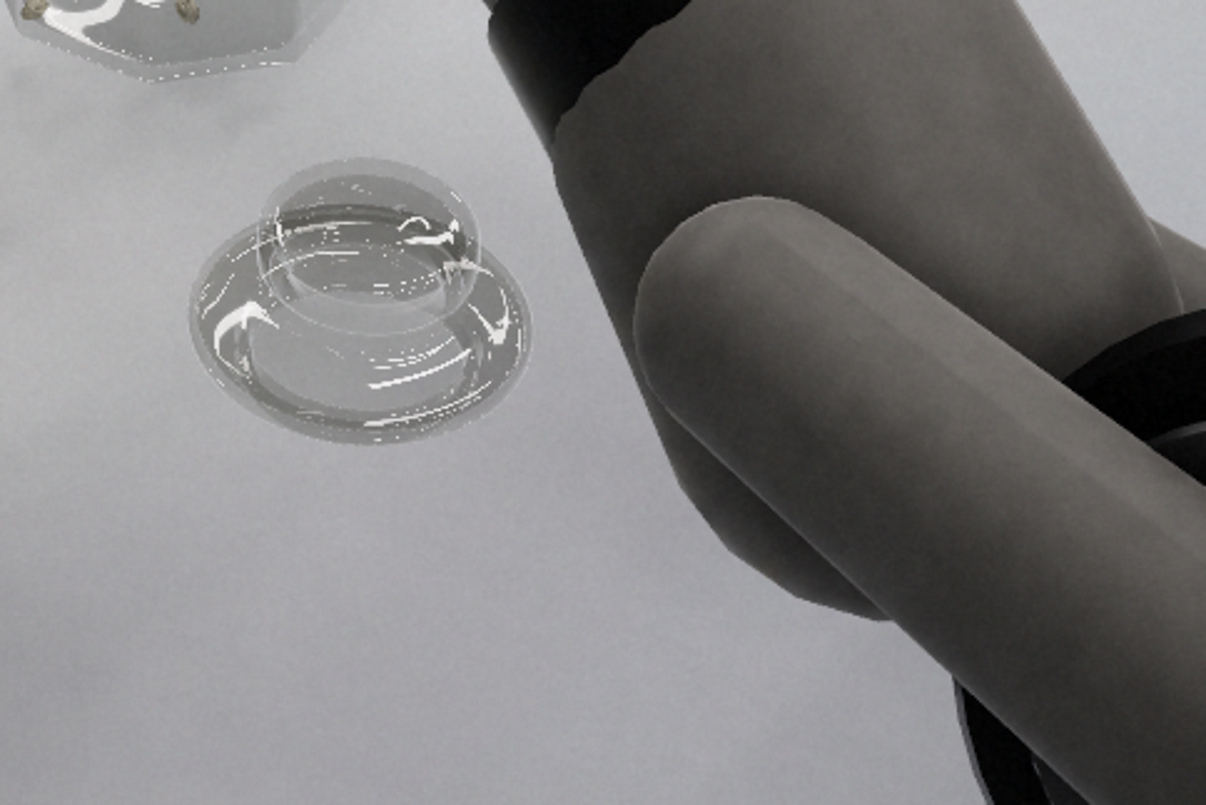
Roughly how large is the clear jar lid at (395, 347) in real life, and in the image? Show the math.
Real span ≈ 8.1 cm
Endpoints: (261, 213), (471, 423)
Span in pixels = √((471 − 261)² + (423 − 213)²) = 297 px
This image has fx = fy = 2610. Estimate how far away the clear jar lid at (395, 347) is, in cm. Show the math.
Depth = focal length × real span ÷ span in pixels = 2610 × 8.1 ÷ 297 = 71.2 cm
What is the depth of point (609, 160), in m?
0.342
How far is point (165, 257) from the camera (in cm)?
77.5
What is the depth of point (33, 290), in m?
0.759
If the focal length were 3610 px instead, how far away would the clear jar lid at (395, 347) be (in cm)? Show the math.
Depth = focal length × real span ÷ span in pixels = 3610 × 8.1 ÷ 297 = 98.5 cm
